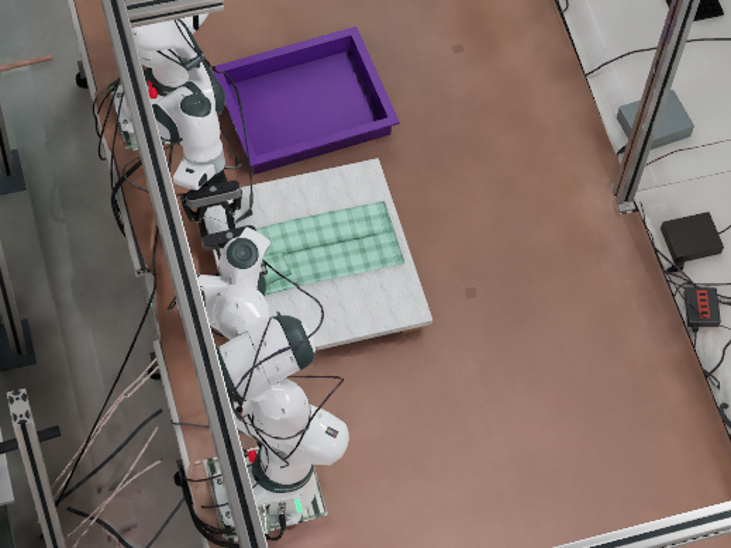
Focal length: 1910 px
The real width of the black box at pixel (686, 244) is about 0.4 ft.
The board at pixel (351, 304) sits 14.4 ft from the camera.
